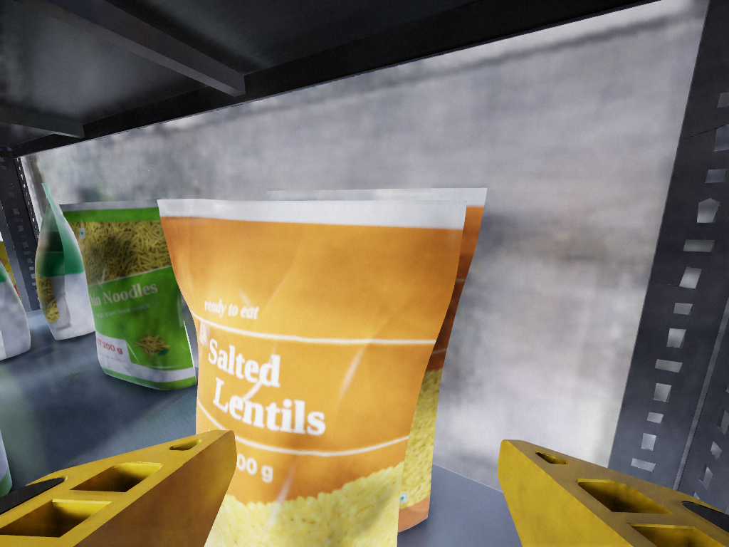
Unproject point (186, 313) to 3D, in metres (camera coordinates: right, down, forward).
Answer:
(-0.322, 0.071, 0.485)

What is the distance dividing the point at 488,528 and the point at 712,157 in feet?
0.937

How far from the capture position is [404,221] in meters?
0.104

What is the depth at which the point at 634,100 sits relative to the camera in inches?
7.13

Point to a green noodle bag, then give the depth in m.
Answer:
(140, 318), 0.346 m

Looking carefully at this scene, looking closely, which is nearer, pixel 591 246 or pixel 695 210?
pixel 695 210

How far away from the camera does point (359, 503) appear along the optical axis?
0.117 meters

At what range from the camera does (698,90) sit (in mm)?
145

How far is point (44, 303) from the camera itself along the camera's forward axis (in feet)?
1.617

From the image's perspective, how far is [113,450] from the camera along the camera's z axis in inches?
10.91

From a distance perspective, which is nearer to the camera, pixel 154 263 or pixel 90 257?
pixel 154 263

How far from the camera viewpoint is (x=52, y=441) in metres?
0.288

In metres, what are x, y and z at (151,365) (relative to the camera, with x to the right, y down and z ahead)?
(-0.286, 0.123, 0.359)

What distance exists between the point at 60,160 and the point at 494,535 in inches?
37.58

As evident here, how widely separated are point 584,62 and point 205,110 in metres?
0.359

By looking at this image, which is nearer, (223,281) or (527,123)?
(223,281)

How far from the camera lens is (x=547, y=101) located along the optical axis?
202mm

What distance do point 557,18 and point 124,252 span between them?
48.5cm
